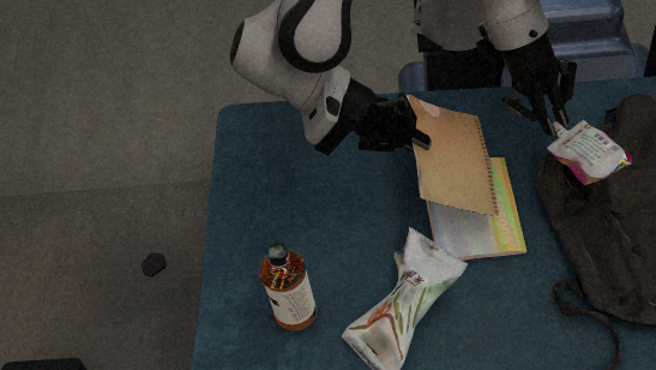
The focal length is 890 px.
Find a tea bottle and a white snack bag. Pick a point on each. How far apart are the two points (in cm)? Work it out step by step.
Tea bottle: at (300, 305), depth: about 136.0 cm
White snack bag: at (389, 321), depth: about 135.4 cm
Offset across the image: about 13.7 cm
Depth offset = 136.0 - 135.4 = 0.6 cm
Distance = sqrt(offset across the image^2 + depth offset^2) = sqrt(13.7^2 + 0.6^2) = 13.7 cm
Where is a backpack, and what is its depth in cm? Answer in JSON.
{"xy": [651, 230], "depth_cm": 145.7}
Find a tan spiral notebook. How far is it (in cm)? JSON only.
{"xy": [447, 162], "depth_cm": 145.9}
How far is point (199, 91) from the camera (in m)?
2.823
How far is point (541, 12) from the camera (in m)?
1.336
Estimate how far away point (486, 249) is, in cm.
148.0
